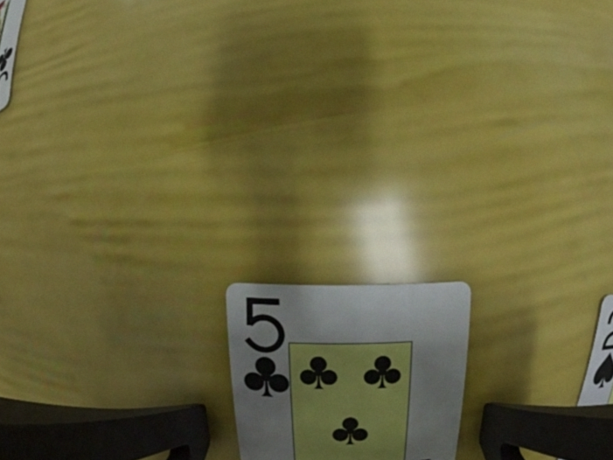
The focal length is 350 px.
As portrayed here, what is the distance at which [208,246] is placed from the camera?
0.090m

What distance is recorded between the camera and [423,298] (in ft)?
0.272

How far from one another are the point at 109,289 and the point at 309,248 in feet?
0.205

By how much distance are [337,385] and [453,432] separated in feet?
0.123

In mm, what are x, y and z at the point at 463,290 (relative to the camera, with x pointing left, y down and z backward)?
(-40, 16, -82)

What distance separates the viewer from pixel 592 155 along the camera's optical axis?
0.079 meters

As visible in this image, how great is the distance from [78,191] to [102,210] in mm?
13

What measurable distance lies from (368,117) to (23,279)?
131 mm

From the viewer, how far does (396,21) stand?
8.6 centimetres

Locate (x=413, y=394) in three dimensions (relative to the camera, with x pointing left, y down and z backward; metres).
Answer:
(-0.027, 0.045, -0.083)

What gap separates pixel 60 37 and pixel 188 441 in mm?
145

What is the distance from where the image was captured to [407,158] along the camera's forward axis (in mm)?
85

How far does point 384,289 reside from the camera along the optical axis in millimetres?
84

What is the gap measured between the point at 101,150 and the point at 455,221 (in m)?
0.106

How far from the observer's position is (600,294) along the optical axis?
0.259 ft

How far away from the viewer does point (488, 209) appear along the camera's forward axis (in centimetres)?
8.3

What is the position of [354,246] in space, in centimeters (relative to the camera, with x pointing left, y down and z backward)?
(-1.2, 0.4, -8.7)

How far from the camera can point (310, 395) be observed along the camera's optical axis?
8.6 centimetres
